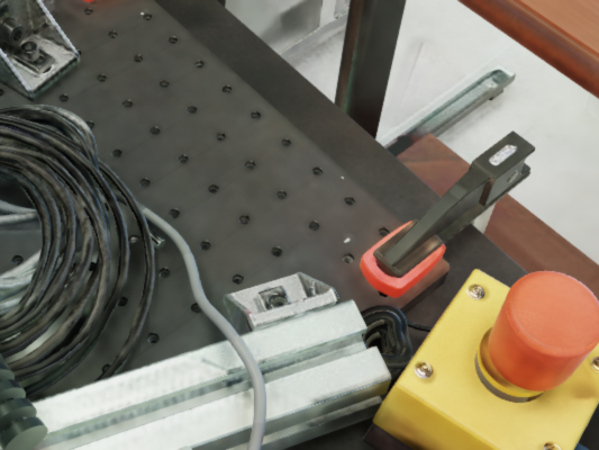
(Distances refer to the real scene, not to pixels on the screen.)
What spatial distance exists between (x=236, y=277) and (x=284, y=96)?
0.135 m

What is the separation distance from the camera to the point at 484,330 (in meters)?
0.373

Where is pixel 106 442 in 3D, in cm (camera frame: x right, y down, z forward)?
(-7.4, 8.3, 33.8)

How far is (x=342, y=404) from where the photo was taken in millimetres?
366

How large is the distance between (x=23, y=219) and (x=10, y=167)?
0.029 metres

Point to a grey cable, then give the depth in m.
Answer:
[262, 410], 0.342 m

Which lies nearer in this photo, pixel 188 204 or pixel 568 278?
pixel 568 278

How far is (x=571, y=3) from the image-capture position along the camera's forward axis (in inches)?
20.41

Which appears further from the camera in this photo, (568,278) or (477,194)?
(477,194)

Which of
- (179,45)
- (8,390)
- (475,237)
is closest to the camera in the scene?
(8,390)

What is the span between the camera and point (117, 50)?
0.516 m

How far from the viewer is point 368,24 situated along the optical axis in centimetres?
103.1

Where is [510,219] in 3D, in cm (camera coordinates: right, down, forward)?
(30.8, -0.7, 130.1)

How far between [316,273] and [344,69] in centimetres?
68.7

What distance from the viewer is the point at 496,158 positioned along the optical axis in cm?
44.5

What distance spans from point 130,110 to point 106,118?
14 mm

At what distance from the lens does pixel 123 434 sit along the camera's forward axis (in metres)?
0.340

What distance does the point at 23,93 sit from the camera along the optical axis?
0.487 metres
